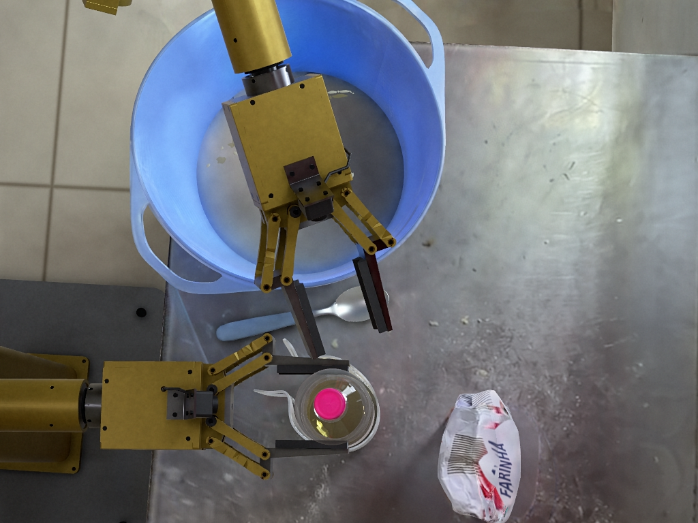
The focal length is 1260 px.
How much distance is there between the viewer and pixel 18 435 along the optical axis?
71.22 inches

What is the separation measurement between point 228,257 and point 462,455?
0.319 metres

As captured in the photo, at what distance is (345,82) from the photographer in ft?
4.666

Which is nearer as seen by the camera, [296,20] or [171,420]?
[171,420]

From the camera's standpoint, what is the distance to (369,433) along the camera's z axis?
1379 mm

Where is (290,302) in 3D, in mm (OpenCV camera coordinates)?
(-51, 36, 1089)

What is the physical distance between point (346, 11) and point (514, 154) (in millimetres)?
269

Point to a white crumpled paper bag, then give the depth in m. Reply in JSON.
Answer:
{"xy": [473, 464], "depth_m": 1.248}

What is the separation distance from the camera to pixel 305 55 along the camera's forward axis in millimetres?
1393

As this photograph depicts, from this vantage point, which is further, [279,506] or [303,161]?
[279,506]

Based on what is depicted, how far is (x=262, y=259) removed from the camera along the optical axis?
3.595ft

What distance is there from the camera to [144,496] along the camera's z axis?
6.870 feet

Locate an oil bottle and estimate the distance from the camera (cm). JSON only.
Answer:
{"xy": [339, 404], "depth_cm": 112.7}

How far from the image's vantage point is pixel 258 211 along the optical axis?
4.601 feet

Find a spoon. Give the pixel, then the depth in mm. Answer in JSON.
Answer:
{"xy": [260, 325], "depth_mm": 1392}

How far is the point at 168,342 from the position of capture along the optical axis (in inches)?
55.25

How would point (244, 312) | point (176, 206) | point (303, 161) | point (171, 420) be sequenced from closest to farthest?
point (303, 161), point (171, 420), point (176, 206), point (244, 312)

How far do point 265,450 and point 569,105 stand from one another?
1.789ft

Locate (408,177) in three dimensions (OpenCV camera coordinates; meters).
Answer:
(0.065, -0.092, 1.378)

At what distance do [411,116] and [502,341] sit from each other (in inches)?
10.52
